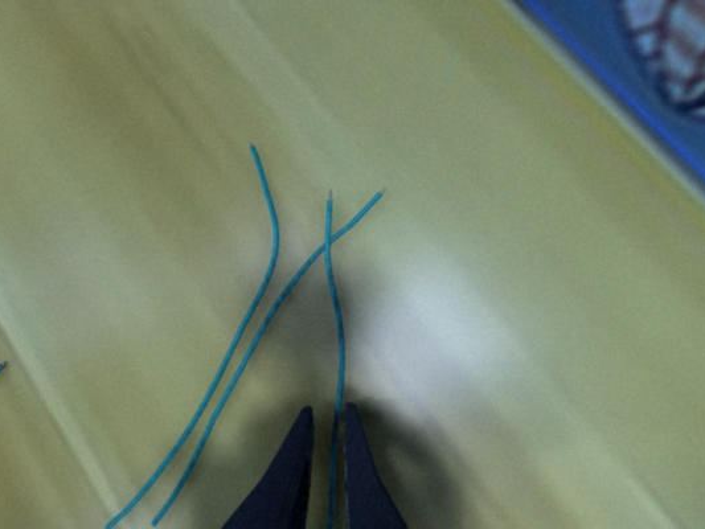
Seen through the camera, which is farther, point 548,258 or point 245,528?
point 548,258

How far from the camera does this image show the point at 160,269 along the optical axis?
140mm

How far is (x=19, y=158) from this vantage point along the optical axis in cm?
15.2

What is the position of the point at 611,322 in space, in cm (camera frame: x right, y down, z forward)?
(9.7, 2.1, 12.2)

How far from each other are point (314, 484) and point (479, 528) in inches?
2.45

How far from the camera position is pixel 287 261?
5.34 inches

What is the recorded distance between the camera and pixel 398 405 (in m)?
0.13

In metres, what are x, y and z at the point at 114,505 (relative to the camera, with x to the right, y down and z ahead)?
(-0.096, 0.097, 0.131)

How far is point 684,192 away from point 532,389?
0.10 m

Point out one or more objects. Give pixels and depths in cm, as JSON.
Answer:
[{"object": "teal blue wire", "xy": [340, 329], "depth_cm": 12.8}]

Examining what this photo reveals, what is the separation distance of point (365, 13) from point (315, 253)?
10.9cm

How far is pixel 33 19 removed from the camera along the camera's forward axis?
159 millimetres

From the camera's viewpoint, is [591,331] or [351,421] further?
[591,331]

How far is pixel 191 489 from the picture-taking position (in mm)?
129

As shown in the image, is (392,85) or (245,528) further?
(392,85)

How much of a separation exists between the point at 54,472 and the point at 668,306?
250mm

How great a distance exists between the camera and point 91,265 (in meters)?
0.14

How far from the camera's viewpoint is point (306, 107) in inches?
5.59
